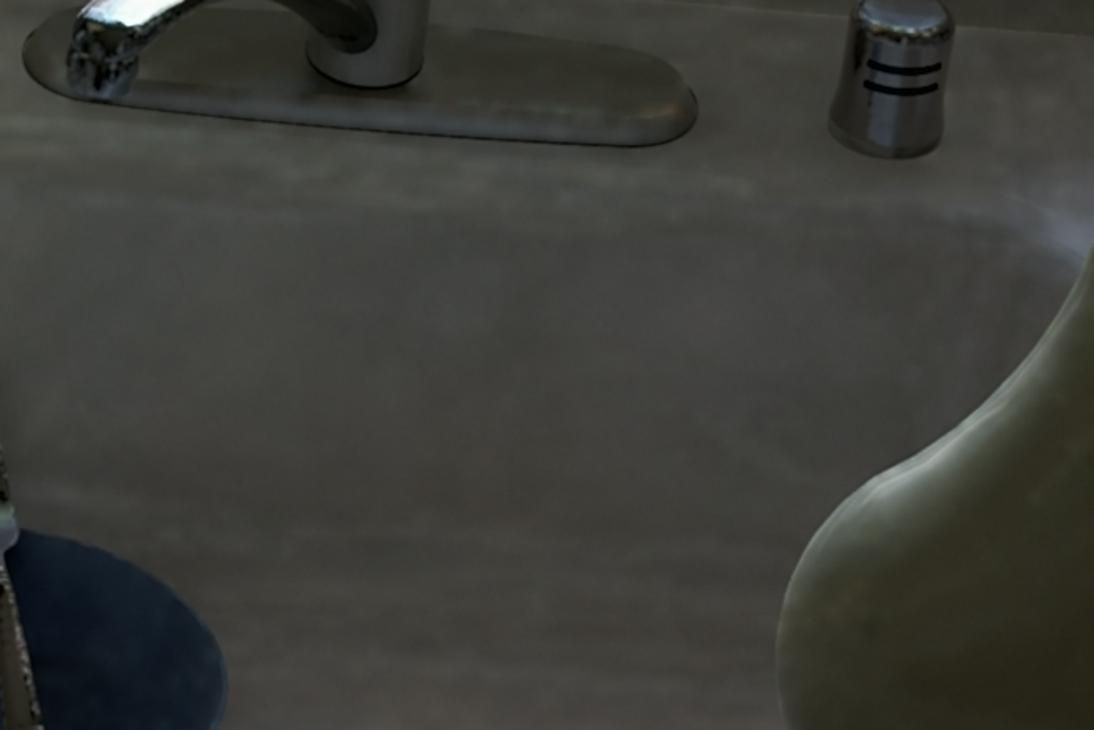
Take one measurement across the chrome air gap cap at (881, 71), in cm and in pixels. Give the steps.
Actual span ≈ 4.0 cm
Edge pixels: (842, 67), (947, 79)
Span in pixels = √((947 - 842)² + (79 - 67)²) = 106 px
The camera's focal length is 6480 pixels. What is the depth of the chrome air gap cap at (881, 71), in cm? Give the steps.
Depth = focal length · actual span / span in pixels = 6480 · 4.0 / 106 = 244.5 cm
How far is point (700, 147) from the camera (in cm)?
247.2
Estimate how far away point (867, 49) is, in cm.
245.3
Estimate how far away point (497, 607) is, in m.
2.522
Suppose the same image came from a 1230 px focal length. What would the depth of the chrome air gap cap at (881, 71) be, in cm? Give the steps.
Depth = focal length · actual span / span in pixels = 1230 · 4.0 / 106 = 46.4 cm
